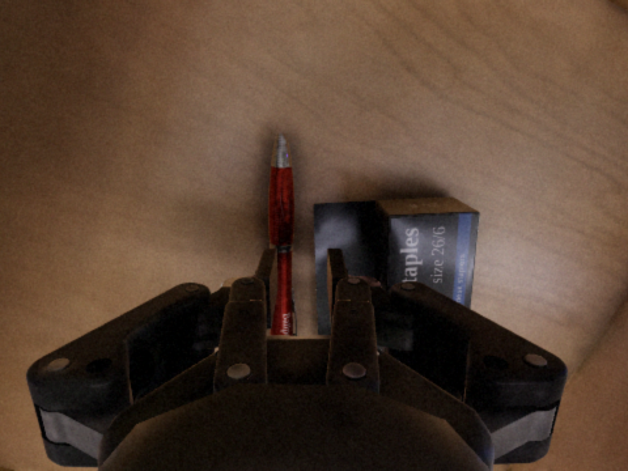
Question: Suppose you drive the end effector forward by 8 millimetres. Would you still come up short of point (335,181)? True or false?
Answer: True

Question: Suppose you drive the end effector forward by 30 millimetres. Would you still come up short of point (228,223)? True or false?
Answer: False

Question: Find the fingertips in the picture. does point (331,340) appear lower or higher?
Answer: Lower

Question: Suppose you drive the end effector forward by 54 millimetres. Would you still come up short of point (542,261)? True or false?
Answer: False

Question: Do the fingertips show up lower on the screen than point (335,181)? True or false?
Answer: True

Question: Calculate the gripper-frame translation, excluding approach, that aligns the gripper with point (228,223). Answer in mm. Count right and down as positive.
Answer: (-38, -17)

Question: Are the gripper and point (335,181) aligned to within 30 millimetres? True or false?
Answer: False

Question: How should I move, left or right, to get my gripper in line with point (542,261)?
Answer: right

